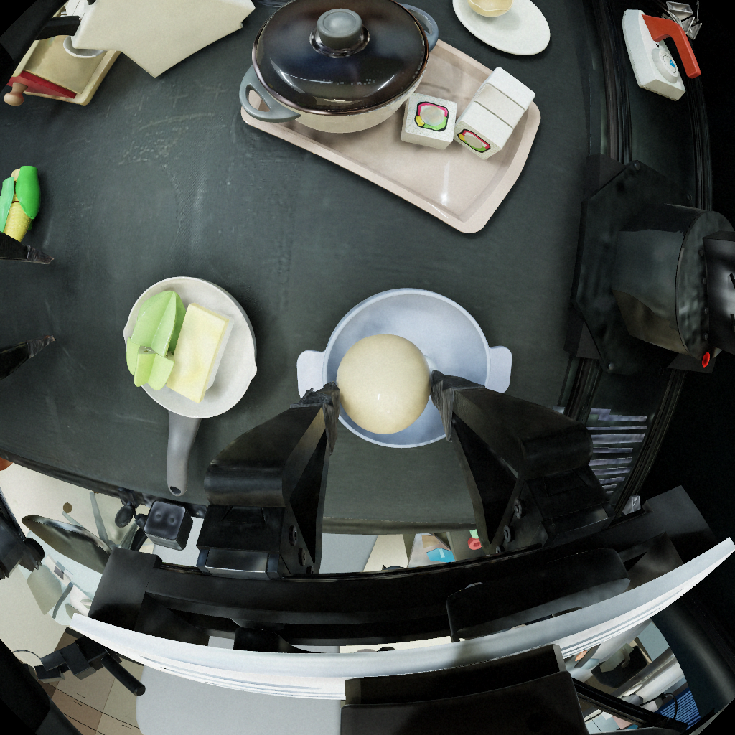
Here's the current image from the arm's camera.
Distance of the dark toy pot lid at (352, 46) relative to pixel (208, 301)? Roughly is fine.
around 22 centimeters

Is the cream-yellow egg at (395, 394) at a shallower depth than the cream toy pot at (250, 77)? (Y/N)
Y

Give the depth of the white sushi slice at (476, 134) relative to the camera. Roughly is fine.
around 20 centimeters

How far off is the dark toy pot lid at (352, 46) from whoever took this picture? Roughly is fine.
around 14 centimeters

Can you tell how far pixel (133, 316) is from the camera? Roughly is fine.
around 23 centimeters

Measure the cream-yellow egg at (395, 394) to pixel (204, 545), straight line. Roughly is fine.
around 8 centimeters

